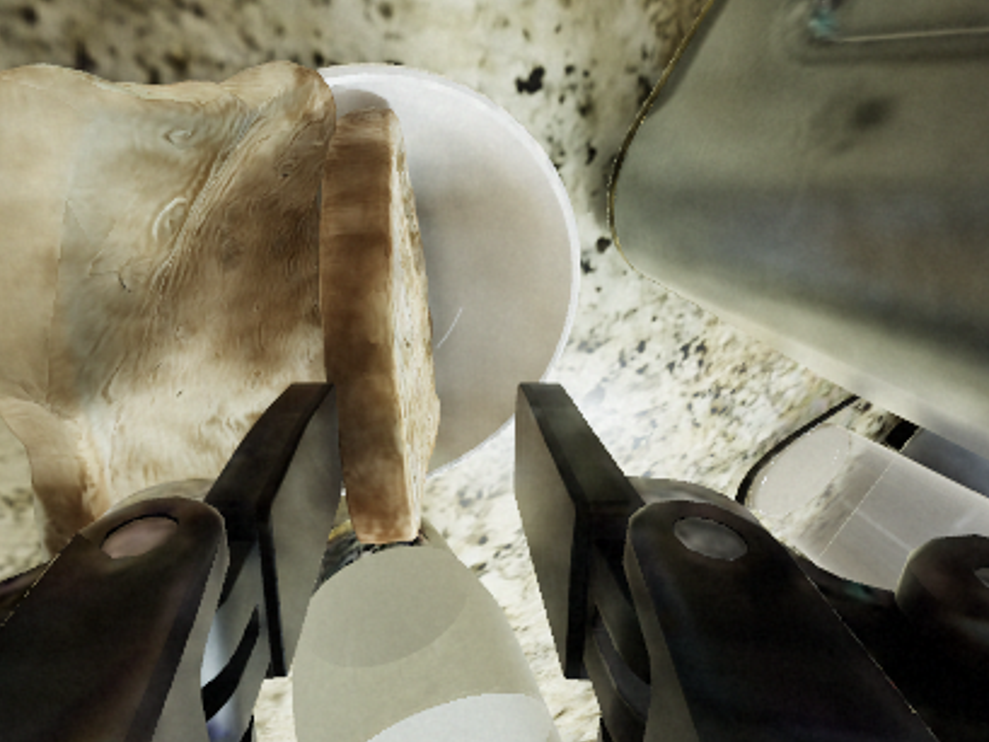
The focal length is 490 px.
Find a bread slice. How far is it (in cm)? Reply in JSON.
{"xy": [400, 445], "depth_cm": 8.5}
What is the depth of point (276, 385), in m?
0.12
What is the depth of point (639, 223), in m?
0.16
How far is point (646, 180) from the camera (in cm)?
15.6
